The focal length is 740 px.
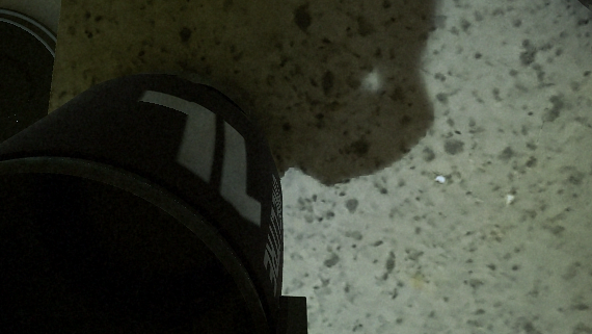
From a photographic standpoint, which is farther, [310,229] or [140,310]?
[310,229]

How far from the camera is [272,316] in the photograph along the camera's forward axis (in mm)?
181

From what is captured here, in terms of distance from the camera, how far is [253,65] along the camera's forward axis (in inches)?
13.88

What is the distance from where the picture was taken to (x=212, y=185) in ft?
0.620

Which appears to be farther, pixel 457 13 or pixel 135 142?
pixel 457 13

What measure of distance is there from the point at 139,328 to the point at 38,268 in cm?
4.6

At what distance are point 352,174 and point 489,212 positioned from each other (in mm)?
73

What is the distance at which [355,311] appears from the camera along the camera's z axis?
393 mm

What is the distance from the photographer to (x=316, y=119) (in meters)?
0.361

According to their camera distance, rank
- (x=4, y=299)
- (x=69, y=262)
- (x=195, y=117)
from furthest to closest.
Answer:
(x=69, y=262) → (x=4, y=299) → (x=195, y=117)

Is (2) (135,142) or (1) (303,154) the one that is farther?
(1) (303,154)

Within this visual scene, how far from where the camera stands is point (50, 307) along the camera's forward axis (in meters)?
0.281

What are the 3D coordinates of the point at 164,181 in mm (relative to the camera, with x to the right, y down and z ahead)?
(-30, 3, 170)

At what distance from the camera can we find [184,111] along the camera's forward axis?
9.27 inches

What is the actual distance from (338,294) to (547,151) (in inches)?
5.07

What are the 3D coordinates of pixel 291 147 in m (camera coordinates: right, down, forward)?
(-0.002, -0.010, 0.365)

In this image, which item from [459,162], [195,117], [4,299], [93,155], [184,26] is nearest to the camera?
[93,155]

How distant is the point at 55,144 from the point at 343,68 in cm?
20.1

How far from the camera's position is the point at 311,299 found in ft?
1.281

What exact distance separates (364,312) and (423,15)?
157 mm

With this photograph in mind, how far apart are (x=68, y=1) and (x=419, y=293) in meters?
0.228

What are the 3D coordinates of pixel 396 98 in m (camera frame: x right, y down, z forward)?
(0.048, -0.033, 0.359)

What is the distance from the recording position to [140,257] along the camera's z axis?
31.2 centimetres
